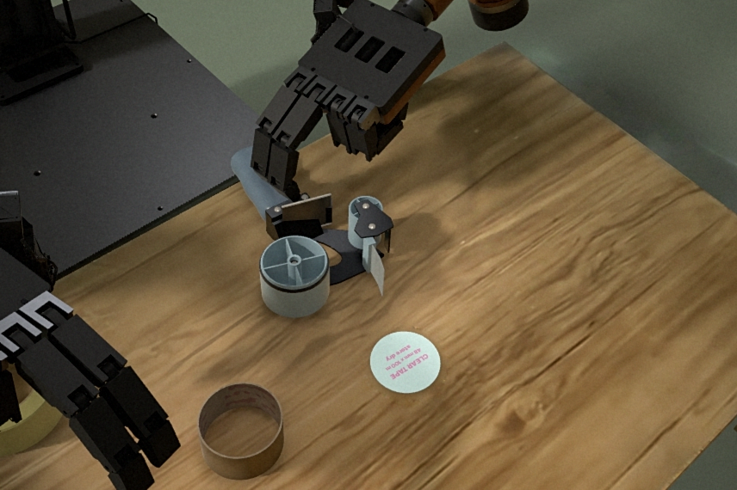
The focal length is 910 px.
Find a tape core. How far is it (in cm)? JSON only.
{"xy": [224, 402], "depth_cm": 91.0}
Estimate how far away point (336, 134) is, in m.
1.03
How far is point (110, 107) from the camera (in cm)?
168.5
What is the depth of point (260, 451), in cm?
85.1
